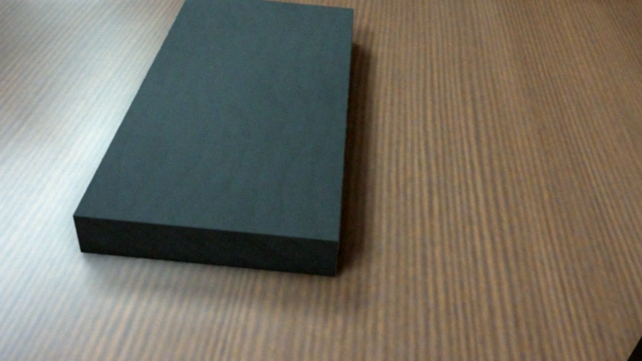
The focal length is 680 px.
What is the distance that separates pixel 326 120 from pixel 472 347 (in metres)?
0.07

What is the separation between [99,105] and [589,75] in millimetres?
169

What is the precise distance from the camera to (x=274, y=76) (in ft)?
0.67

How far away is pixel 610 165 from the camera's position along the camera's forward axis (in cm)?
20.1

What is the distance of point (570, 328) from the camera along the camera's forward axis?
0.15m

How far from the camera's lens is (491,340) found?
0.15m

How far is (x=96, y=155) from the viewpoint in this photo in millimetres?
188

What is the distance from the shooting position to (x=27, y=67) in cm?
22.1

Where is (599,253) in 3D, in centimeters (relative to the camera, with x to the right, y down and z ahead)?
(7.1, 1.9, 17.1)

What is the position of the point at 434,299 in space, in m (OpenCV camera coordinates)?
(0.026, 0.028, 0.156)

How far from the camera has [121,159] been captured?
6.59 inches

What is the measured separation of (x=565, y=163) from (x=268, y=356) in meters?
0.11

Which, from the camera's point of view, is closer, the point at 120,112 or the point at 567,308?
the point at 567,308

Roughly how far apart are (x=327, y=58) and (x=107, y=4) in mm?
100

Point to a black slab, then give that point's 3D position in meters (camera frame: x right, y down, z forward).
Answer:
(194, 149), at (-0.032, -0.008, 0.173)

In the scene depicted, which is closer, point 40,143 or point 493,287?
point 493,287

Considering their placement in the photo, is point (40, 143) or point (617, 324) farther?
point (40, 143)

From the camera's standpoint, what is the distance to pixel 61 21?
246 millimetres
